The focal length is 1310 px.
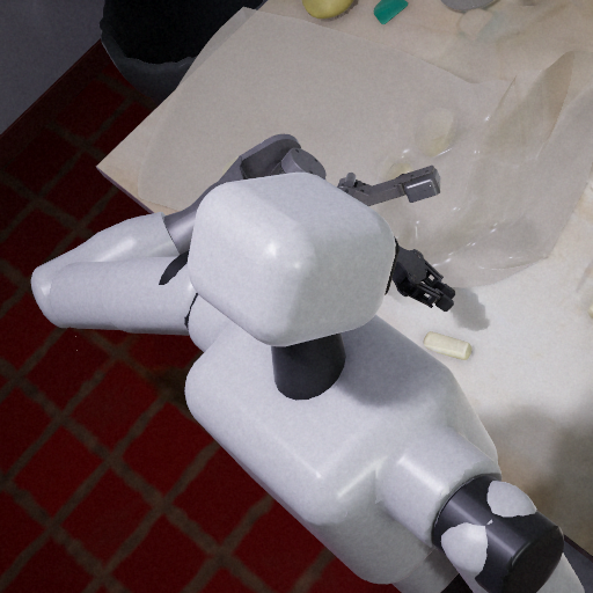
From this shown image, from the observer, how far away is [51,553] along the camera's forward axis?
289.1 centimetres

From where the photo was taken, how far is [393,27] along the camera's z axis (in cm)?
214.8

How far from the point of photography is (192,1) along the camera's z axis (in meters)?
2.80

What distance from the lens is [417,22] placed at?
2133 millimetres

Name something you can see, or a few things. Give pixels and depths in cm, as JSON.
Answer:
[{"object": "pale dough roll", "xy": [452, 346], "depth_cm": 176.1}, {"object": "green block", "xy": [390, 6], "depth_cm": 217.0}]

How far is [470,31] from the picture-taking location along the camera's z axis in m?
2.08

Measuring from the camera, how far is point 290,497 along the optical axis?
121.8cm

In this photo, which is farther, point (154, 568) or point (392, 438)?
point (154, 568)

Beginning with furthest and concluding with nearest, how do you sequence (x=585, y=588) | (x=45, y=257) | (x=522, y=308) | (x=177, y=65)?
(x=45, y=257), (x=177, y=65), (x=585, y=588), (x=522, y=308)

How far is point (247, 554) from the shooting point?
270.5 cm

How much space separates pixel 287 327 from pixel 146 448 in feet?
6.20

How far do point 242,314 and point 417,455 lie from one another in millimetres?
213

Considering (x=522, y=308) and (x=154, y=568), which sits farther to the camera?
(x=154, y=568)

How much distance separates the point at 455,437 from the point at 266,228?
27.6cm

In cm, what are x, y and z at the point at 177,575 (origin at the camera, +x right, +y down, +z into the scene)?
(-24.9, 58.5, 274.1)

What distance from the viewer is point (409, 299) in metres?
1.85

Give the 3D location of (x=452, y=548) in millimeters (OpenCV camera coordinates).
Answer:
(136, 221, 1143)

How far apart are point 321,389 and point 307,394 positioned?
0.01 meters
